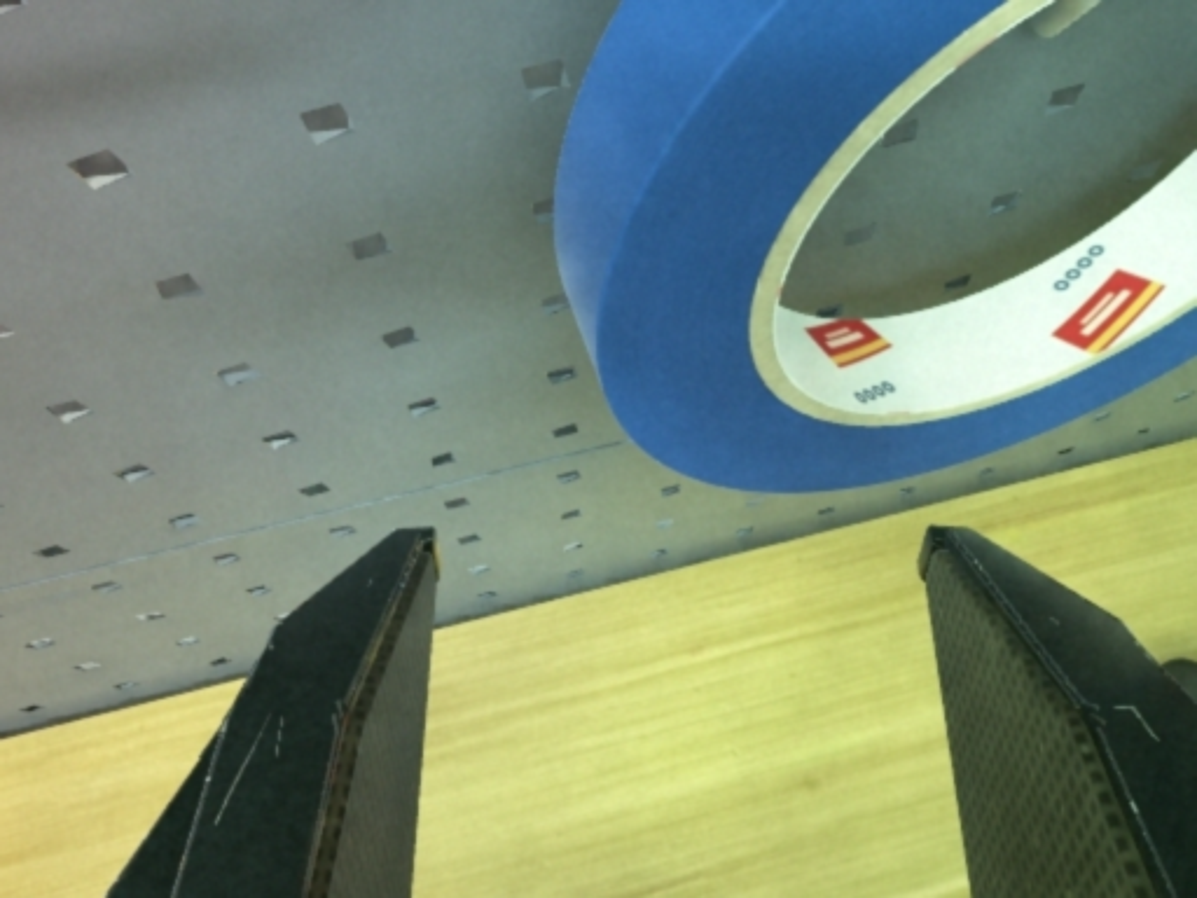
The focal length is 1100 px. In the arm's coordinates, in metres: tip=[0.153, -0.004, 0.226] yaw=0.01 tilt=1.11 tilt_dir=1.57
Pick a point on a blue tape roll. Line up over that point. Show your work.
Blue tape roll: pixel (725, 129)
Going straight down, the gripper lands at: (620, 769)
Offset right in the picture ~ 0.003 m
Offset up in the picture ~ 0.031 m
Picture right, in the arm's axes = (cos(yaw), sin(yaw)) = (cos(0.01), sin(0.01)) = (1.000, 0.010)
Picture up, in the arm's axes = (-sin(yaw), cos(yaw)) = (-0.010, 1.000)
Move = offset right * picture right + offset up * picture up = 0.003 * (1.000, 0.010) + 0.031 * (-0.010, 1.000) = (0.003, 0.031) m
Goal = tip + move = (0.153, -0.004) + (0.003, 0.031) = (0.156, 0.027) m
Length of the move = sqrt(0.003**2 + 0.031**2) = 0.031 m
Already lined up (within 0.02 m)? 0.031 >= 0.02, so no
